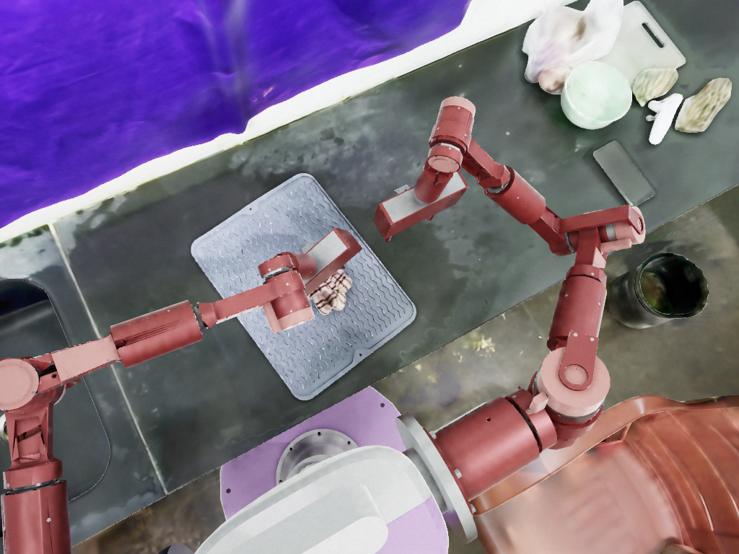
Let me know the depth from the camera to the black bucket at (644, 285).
205.8 cm.
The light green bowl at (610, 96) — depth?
126.9 cm.
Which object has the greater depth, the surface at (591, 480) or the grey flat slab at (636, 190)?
The surface at (591, 480).
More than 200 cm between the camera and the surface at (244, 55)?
No.
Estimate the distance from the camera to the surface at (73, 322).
104.7 cm.
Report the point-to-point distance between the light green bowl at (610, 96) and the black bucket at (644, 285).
103.2 cm.
